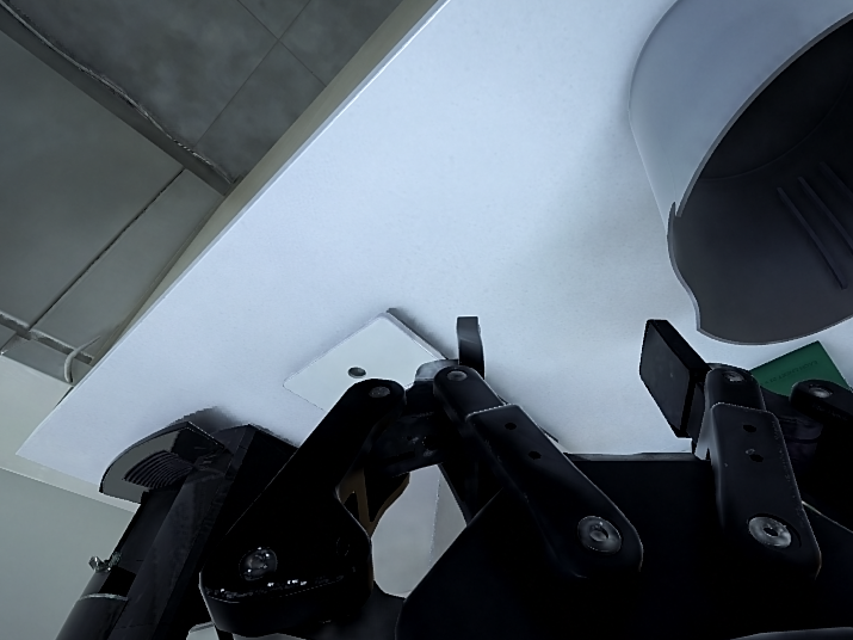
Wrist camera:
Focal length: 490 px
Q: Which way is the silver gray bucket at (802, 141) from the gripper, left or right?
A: Right, I think.
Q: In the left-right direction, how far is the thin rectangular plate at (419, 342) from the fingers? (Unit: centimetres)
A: Looks like 8.0 cm left.
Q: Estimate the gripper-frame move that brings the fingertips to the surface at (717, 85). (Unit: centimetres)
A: The fingertips will meet the surface at (717, 85) after a gripper-frame move of 8.0 cm right, 8.6 cm up and 8.0 cm forward.
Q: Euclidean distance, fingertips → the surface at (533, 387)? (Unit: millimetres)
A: Estimated at 418 mm.
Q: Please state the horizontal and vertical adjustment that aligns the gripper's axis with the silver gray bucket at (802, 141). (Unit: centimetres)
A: Move the gripper 21.2 cm right and 5.8 cm up.
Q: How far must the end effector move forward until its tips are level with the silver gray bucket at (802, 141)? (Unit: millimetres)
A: Approximately 212 mm.
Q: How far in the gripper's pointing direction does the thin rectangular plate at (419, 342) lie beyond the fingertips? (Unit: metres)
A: Roughly 0.300 m.
